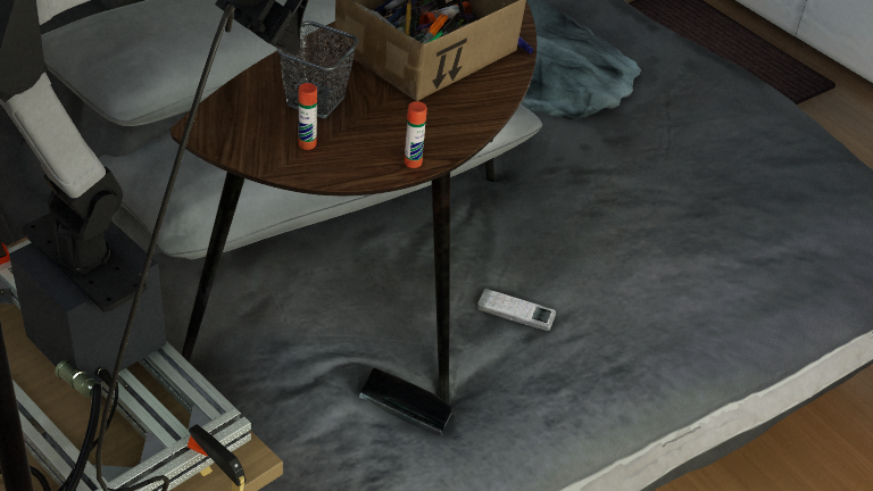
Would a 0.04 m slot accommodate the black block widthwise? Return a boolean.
false
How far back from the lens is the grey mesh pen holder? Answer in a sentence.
The image puts the grey mesh pen holder at a depth of 2.00 m.
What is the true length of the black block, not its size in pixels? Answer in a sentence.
Lengthwise, the black block comes in at around 0.15 m.
